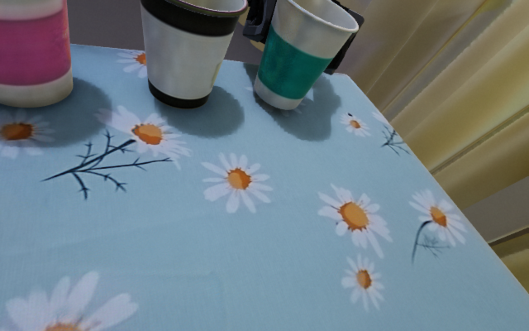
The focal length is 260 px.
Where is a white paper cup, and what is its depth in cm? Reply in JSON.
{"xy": [293, 74], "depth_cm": 23.3}
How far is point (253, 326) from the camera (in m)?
0.145
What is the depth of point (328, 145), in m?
0.275
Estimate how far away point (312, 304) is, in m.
0.164
